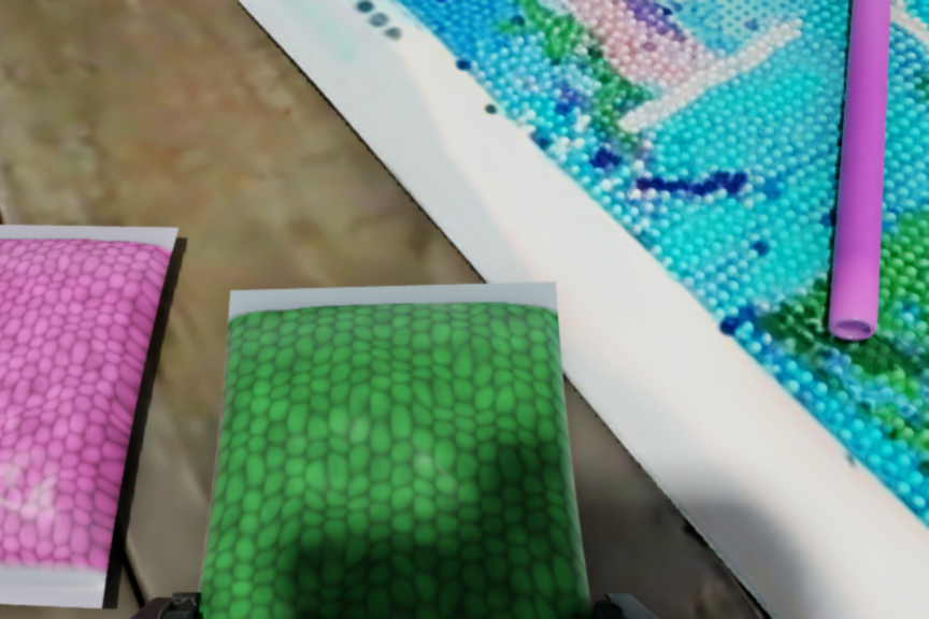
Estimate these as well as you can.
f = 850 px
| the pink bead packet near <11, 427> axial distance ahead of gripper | 43 millimeters |
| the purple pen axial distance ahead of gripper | 83 millimeters |
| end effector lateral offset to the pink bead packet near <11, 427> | 60 millimeters left |
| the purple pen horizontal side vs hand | right |
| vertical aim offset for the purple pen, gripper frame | 30 millimeters up |
